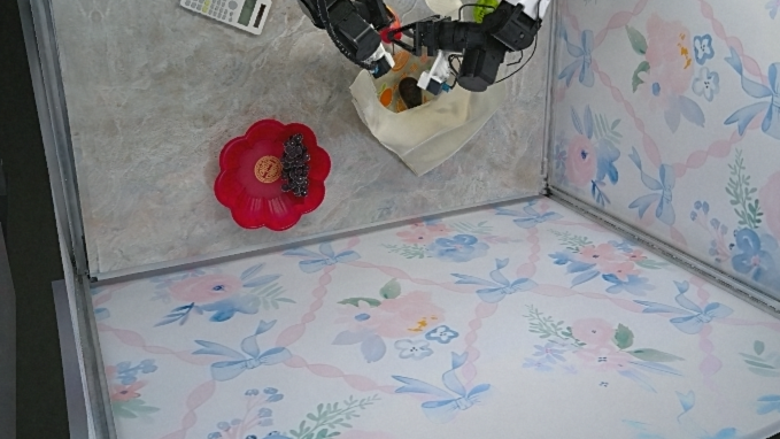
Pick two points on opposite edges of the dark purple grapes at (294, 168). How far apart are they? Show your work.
Real span: about 13.0 cm
Opposite edges: (294, 135), (294, 194)
Span in the image = 194 - 135 = 59 px
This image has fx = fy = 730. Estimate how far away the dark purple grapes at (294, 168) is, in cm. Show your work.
Depth = focal length * real span / span in the image = 730 * 13.0 / 59 = 160.8 cm
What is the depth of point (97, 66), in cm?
138.0
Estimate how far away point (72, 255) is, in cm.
156.3
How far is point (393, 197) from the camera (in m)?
1.786
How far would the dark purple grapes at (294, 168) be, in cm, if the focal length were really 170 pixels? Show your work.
Depth = focal length * real span / span in the image = 170 * 13.0 / 59 = 37.5 cm
